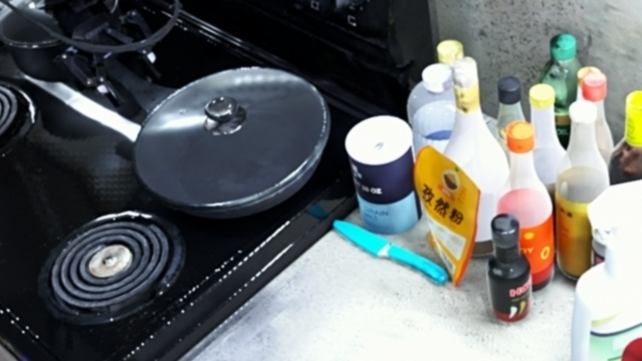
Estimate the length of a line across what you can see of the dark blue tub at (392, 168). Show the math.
Actual span ~ 16.1 cm
Edge pixels: (375, 117), (392, 234)
Apparent span = sqrt((392 - 375)**2 + (234 - 117)**2) = 118 px
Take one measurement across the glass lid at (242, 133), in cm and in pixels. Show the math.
Actual span ~ 26.5 cm
Edge pixels: (134, 169), (325, 106)
Apparent span = sqrt((325 - 134)**2 + (169 - 106)**2) = 201 px
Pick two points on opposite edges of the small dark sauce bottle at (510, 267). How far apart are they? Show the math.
Actual span ~ 5.2 cm
Edge pixels: (485, 269), (530, 266)
Apparent span = sqrt((530 - 485)**2 + (269 - 266)**2) = 45 px
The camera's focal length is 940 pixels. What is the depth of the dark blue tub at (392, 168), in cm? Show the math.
Depth = focal length * actual span / apparent span = 940 * 16.1 / 118 = 128.3 cm
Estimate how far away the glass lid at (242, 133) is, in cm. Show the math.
Depth = focal length * actual span / apparent span = 940 * 26.5 / 201 = 123.9 cm
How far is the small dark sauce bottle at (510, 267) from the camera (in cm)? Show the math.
Depth = focal length * actual span / apparent span = 940 * 5.2 / 45 = 108.6 cm
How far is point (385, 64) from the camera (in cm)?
132.5
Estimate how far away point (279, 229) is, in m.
1.23
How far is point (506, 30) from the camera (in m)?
1.30
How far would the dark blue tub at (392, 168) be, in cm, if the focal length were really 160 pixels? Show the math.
Depth = focal length * actual span / apparent span = 160 * 16.1 / 118 = 21.8 cm
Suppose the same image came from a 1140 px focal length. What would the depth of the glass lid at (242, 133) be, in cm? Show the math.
Depth = focal length * actual span / apparent span = 1140 * 26.5 / 201 = 150.3 cm
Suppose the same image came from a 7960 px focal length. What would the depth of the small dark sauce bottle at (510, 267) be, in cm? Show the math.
Depth = focal length * actual span / apparent span = 7960 * 5.2 / 45 = 919.8 cm
